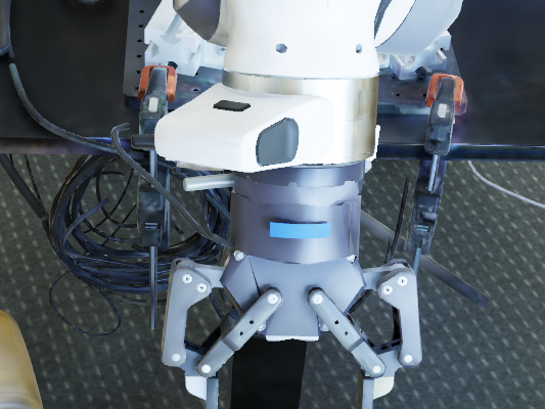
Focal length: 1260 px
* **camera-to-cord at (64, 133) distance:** 1.049 metres
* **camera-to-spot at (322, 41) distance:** 0.665 metres
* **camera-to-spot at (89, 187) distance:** 2.143 metres
